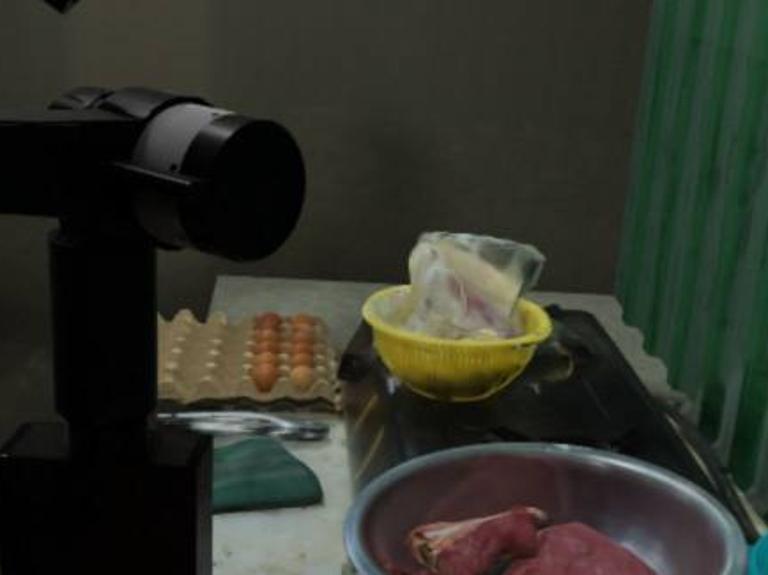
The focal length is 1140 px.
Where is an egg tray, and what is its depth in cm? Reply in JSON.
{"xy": [192, 368], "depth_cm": 158.4}
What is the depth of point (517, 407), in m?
1.324
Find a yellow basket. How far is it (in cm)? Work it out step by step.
Pixel: (453, 370)
Edges: (373, 337), (532, 354)
Size in the image = sqrt((532 - 373)^2 + (354 - 337)^2) = 160 px
Real size: about 18.2 cm
Distance from the camera = focal length * real size / size in the image = 1140 * 18.2 / 160 = 129.7 cm
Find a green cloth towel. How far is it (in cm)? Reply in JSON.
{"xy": [257, 485], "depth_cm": 128.4}
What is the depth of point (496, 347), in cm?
124.4
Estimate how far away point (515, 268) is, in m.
1.376
